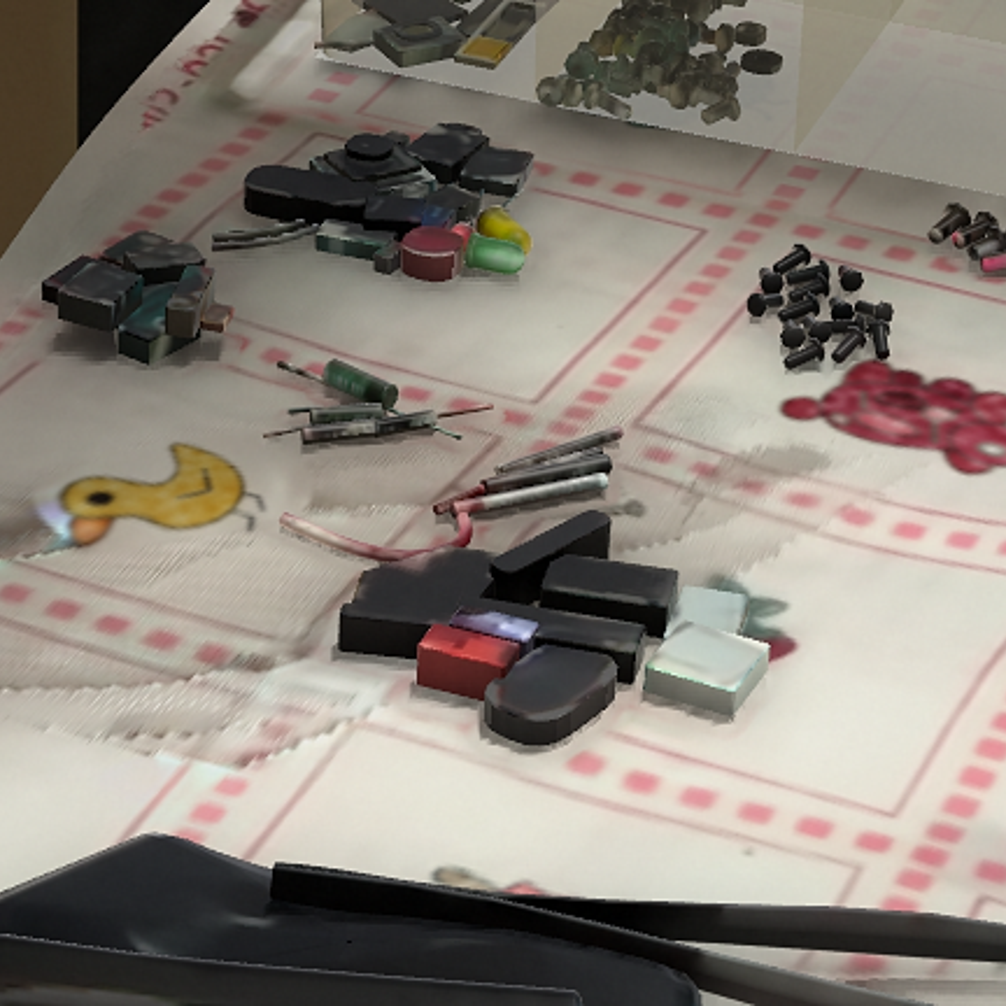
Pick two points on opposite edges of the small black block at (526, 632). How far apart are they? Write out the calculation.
True span: about 2.5 cm
Edges: (452, 618), (643, 656)
Apparent span = sqrt((643 - 452)^2 + (656 - 618)^2) = 195 px
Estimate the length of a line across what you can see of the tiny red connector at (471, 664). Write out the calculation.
True span: about 1.2 cm
Edges: (417, 652), (507, 673)
Apparent span = sqrt((507 - 417)^2 + (673 - 652)^2) = 92 px
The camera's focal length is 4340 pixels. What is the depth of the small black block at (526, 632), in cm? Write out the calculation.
Depth = focal length * true span / apparent span = 4340 * 2.5 / 195 = 55.6 cm
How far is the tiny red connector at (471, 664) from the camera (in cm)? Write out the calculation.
Depth = focal length * true span / apparent span = 4340 * 1.2 / 92 = 56.6 cm
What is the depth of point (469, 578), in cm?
56.8
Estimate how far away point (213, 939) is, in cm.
49.4
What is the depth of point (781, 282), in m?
0.646
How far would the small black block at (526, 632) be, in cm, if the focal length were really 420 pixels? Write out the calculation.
Depth = focal length * true span / apparent span = 420 * 2.5 / 195 = 5.4 cm
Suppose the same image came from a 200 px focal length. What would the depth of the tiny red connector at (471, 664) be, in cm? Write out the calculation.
Depth = focal length * true span / apparent span = 200 * 1.2 / 92 = 2.6 cm
